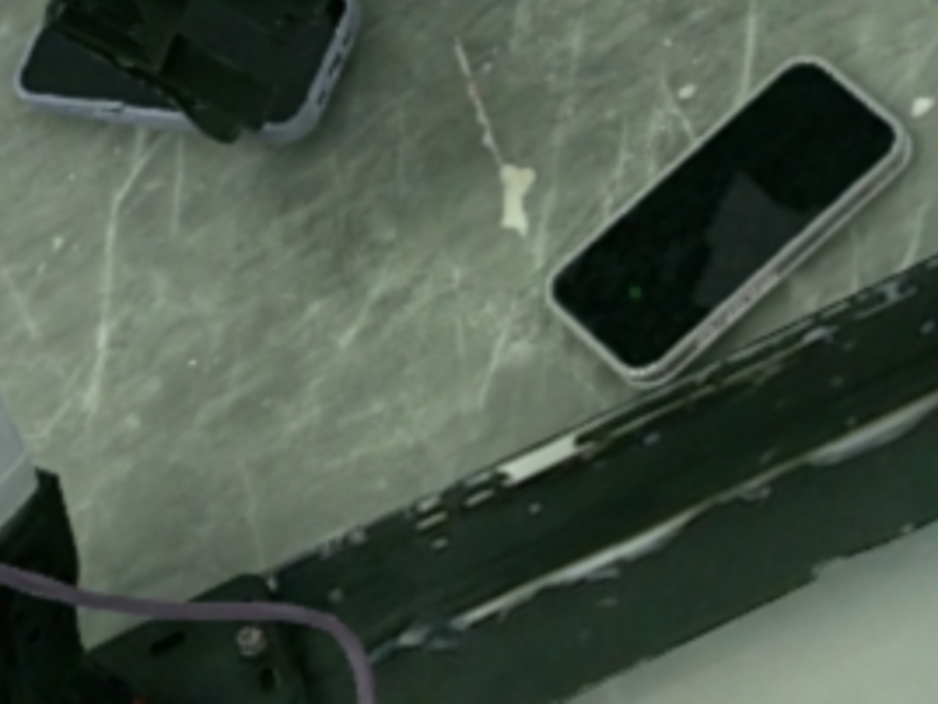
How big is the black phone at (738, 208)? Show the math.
True size ≈ 15.2 cm
Opposite edges: (588, 345), (866, 94)
Size in the image = √((866 - 588)² + (345 - 94)²) = 375 px
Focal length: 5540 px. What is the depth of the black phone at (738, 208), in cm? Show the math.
Depth = focal length × true size / size in the image = 5540 × 15.2 / 375 = 224.6 cm
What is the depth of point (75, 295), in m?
2.347
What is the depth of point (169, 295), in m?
2.329
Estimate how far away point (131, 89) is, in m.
2.385
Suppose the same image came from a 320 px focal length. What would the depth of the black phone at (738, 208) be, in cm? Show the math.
Depth = focal length × true size / size in the image = 320 × 15.2 / 375 = 13.0 cm
